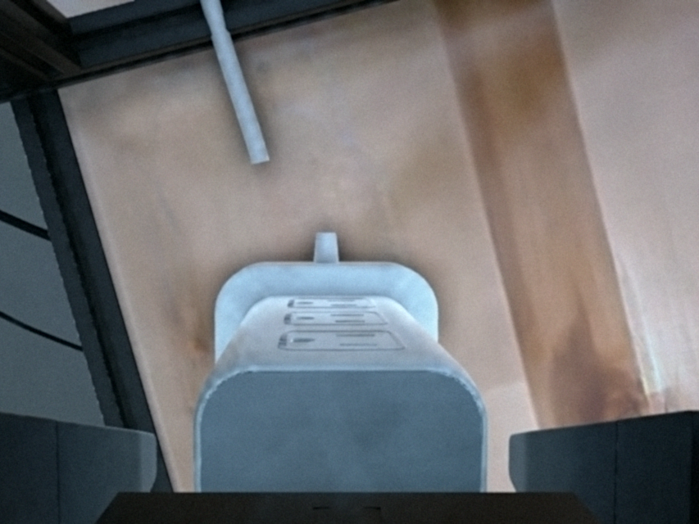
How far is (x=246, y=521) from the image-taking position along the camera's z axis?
2.62 inches

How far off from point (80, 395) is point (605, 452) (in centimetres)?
112.4

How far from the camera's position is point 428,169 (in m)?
0.288

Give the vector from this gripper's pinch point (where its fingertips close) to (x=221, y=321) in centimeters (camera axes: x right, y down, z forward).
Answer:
(-4.4, -2.4, 9.1)

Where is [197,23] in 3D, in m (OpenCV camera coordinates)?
(-0.057, -0.089, 0.260)

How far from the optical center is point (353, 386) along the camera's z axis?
0.140 m

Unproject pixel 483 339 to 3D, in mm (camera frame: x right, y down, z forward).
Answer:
(56, 32, 293)

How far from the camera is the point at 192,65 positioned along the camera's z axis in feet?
0.920

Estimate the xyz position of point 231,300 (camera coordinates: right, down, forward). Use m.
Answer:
(-0.044, 0.014, 0.260)

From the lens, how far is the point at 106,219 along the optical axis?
0.925 feet

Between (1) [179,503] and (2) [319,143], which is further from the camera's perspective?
(2) [319,143]

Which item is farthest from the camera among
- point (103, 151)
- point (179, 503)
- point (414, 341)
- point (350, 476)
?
point (103, 151)

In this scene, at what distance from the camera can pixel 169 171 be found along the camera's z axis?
28.2 centimetres

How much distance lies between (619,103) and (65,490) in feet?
0.841

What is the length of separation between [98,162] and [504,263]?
17.1 cm

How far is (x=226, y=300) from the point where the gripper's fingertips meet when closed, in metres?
0.104

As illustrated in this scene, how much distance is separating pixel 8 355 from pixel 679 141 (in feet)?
3.573

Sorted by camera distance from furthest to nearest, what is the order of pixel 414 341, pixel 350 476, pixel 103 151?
1. pixel 103 151
2. pixel 414 341
3. pixel 350 476

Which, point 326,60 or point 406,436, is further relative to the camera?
point 326,60

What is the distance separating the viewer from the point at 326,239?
0.270 m

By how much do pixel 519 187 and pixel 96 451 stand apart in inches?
8.22

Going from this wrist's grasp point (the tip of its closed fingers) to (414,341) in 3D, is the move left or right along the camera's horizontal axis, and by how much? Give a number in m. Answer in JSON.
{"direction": "right", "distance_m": 0.019}

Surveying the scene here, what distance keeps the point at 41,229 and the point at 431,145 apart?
0.774 ft

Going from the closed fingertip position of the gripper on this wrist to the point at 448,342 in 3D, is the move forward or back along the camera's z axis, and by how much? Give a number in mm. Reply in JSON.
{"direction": "forward", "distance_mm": 122}

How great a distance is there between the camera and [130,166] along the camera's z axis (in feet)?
0.923

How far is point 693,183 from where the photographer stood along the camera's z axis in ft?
0.966
